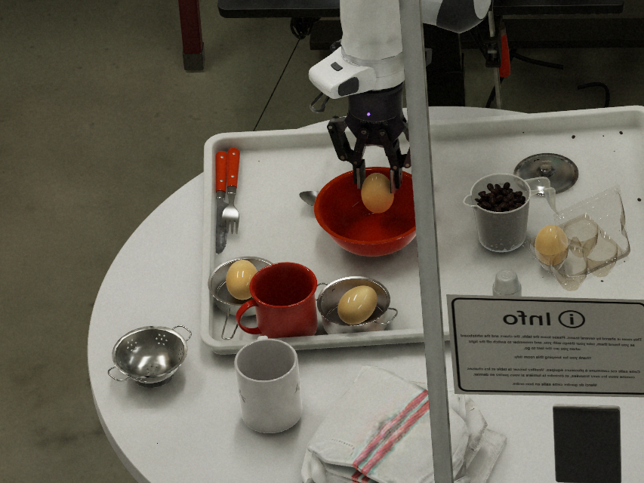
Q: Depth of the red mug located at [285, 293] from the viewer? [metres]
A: 4.24
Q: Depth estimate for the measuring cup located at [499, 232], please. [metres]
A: 4.28
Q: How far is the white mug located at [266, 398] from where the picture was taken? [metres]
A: 4.04
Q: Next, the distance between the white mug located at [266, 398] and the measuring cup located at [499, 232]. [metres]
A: 0.45
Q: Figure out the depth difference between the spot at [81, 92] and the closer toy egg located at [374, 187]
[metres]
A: 1.49
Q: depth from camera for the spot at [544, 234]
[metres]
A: 4.24
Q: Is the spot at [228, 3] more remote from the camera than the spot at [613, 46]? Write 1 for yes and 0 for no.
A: 0
